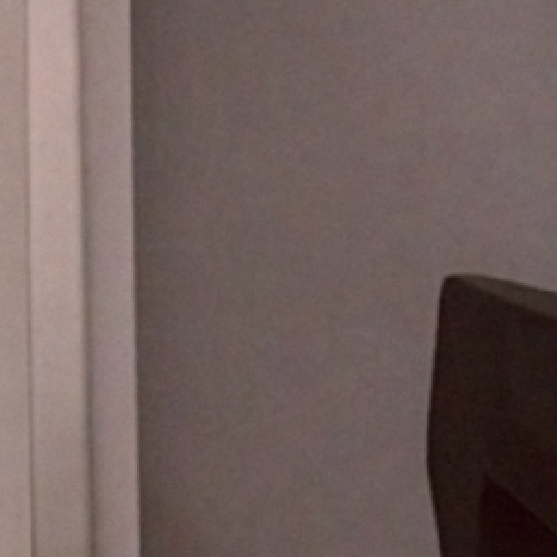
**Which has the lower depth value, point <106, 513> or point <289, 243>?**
point <106, 513>

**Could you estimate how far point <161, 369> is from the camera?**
around 15.3 cm

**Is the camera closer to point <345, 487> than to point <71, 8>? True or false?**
false

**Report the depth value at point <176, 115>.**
around 15.7 cm

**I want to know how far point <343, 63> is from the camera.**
around 15.9 cm

